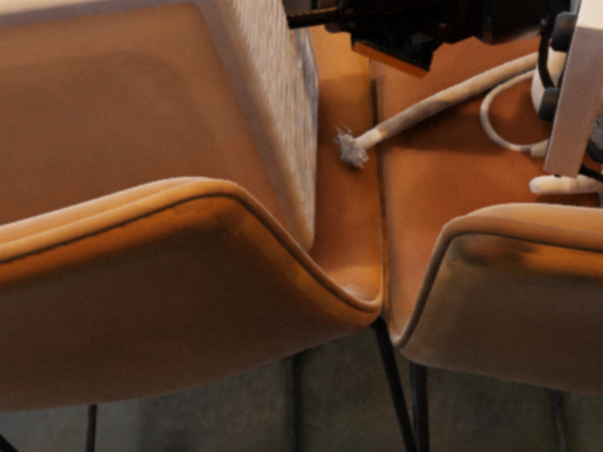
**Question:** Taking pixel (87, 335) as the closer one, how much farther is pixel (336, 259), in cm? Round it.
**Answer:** 18 cm.

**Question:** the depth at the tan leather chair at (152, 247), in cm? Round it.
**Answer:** 28 cm.

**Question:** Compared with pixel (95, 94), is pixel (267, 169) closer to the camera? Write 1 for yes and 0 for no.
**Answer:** 0

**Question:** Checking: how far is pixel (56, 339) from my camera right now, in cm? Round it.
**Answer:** 36 cm.

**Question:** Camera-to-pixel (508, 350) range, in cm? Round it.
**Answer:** 36 cm.

